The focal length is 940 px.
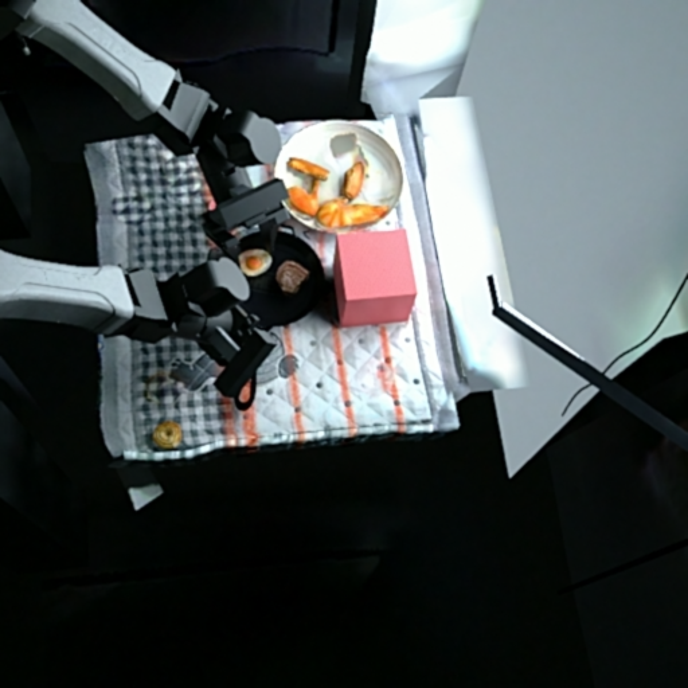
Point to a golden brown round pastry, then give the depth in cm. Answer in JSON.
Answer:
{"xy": [171, 429], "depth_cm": 126.9}

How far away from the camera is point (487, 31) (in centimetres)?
142.4

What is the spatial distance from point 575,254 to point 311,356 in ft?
1.310

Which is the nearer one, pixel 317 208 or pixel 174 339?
pixel 174 339

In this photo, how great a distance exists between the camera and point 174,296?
1.106 meters

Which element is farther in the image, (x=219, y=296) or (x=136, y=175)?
(x=136, y=175)

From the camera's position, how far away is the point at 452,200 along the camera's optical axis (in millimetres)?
1466

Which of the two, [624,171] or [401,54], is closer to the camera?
[624,171]

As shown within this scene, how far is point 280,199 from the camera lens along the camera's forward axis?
1.199 m

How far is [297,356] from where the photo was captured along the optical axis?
1.332 metres

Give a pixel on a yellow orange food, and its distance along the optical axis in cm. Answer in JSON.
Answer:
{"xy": [333, 208], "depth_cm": 139.0}

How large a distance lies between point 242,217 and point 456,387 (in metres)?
0.401

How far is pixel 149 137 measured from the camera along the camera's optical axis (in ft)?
4.731

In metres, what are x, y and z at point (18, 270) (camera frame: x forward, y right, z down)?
(0.935, -0.323, -0.073)

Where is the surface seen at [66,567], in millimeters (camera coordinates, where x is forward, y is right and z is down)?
(1913, -562, 453)

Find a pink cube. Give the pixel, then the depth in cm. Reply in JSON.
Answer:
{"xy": [378, 297], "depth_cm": 126.6}

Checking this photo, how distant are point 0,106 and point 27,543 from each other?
2.401 ft

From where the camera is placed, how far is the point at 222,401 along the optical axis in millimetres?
1300

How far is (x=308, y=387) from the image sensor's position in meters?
1.316

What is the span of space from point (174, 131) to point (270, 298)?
0.290m
